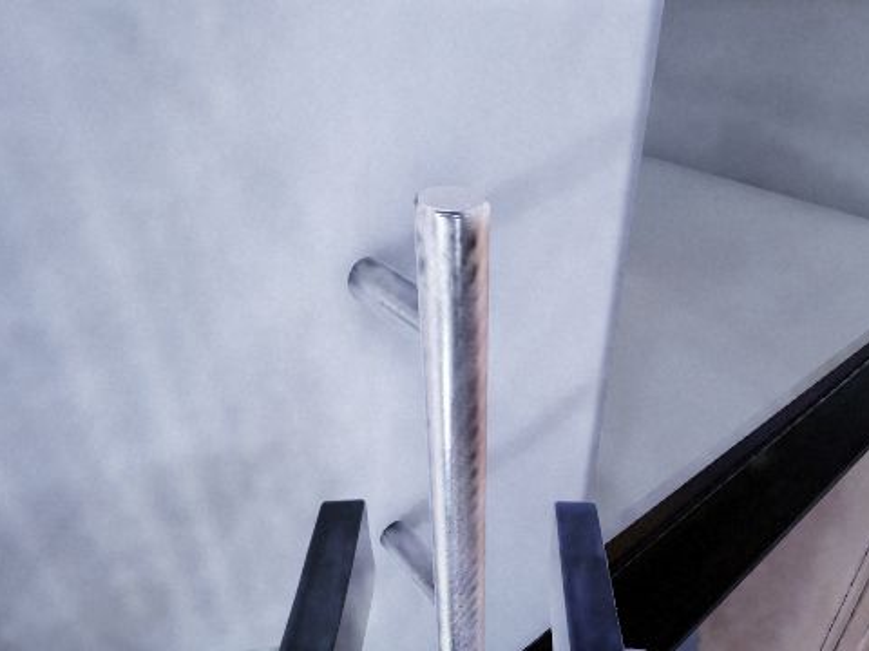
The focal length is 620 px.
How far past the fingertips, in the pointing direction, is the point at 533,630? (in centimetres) about 7.1 cm
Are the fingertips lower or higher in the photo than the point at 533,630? higher
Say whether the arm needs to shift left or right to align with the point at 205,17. left
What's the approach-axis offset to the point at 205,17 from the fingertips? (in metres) about 0.020 m
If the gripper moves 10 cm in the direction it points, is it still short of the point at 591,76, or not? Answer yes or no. no
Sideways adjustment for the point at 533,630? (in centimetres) right by 2.4 cm
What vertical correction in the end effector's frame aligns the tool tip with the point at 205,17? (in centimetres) up by 8.4 cm
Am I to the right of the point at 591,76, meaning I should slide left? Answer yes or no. no
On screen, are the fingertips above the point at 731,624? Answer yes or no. yes
